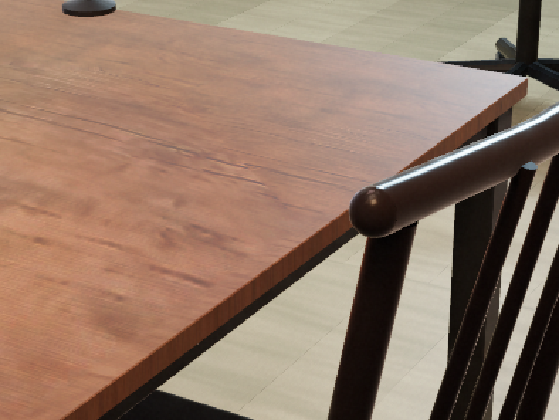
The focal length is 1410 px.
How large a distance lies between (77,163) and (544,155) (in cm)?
48.4

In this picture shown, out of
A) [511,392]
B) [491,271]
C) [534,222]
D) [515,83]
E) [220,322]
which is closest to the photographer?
[491,271]

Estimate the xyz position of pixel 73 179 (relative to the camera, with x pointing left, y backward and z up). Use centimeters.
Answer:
(16.4, -112.2, 2.4)

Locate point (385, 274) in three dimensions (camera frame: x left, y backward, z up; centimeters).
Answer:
(-5.2, -69.3, -3.2)

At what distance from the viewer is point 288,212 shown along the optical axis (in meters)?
1.061

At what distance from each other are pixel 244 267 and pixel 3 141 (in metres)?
0.326

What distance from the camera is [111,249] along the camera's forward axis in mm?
1002

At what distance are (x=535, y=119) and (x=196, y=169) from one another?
407mm

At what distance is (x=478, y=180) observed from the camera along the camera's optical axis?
72.6cm

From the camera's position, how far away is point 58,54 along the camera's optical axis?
4.684 feet

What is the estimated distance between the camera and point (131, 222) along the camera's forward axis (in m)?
1.045

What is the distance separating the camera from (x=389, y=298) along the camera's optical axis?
701 mm

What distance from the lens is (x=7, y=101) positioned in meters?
1.296

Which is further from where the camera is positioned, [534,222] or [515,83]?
[515,83]

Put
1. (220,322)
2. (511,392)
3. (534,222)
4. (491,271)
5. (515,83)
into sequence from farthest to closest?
1. (515,83)
2. (511,392)
3. (220,322)
4. (534,222)
5. (491,271)

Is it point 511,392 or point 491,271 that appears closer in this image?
point 491,271

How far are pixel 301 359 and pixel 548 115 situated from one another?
63.01 inches

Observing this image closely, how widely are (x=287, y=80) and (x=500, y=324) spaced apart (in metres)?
0.499

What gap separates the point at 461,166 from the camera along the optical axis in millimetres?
716

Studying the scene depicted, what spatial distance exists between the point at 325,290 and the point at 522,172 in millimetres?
1850

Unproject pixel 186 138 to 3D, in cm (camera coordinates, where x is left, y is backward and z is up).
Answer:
(7.9, -120.6, 6.1)

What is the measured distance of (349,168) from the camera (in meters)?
1.142
